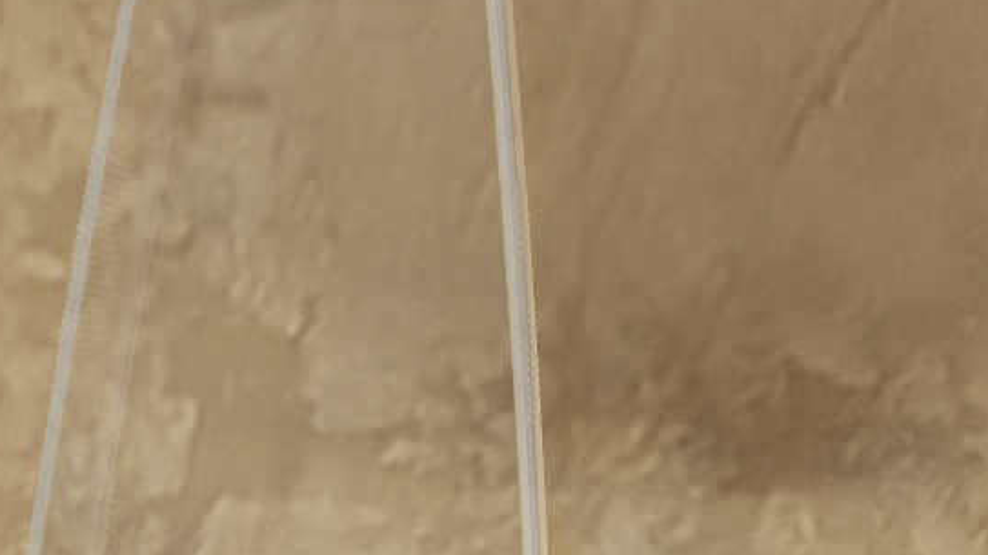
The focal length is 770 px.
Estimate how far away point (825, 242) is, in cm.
10.4
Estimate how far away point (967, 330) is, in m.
0.104
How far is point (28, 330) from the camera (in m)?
0.118
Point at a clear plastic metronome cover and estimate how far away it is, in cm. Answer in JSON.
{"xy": [372, 80], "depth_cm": 10.4}
